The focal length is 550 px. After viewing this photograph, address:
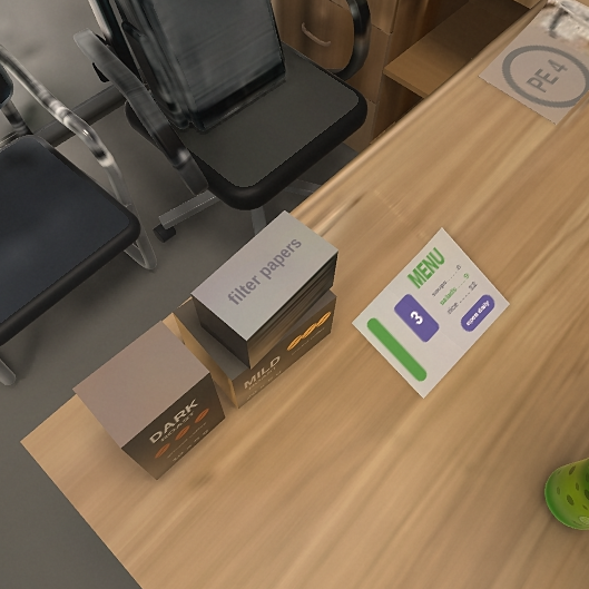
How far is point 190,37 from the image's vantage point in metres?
1.156

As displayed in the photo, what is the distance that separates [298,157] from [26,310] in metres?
0.671

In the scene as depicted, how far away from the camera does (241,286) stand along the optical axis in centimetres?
52.6

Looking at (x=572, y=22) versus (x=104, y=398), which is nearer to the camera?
(x=104, y=398)

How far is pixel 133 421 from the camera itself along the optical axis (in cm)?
48.6

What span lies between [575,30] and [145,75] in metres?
0.886

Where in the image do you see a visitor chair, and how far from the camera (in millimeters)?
(12, 273), 1181 millimeters

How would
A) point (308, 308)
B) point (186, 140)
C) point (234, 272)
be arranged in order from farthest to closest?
point (186, 140)
point (308, 308)
point (234, 272)

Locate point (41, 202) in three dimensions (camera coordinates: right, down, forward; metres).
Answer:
(-0.576, -0.212, 1.270)

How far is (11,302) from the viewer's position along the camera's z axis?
1.149 m

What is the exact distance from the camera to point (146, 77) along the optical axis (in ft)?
3.998

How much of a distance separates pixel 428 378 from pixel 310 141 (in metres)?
0.791

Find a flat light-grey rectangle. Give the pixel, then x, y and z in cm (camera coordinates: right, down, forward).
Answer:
[546, 79], at (43.8, -37.4, 92.3)

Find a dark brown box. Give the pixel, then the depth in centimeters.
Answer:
(166, 379), 50.4 centimeters

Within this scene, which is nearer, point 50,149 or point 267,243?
point 267,243

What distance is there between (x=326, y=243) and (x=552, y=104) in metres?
0.594

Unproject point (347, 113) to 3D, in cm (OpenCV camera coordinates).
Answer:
(13.3, -45.1, 134.1)

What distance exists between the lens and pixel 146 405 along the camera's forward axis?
0.492 meters

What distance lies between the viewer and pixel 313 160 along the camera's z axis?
1.306 meters

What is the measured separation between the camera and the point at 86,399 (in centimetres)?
49.5
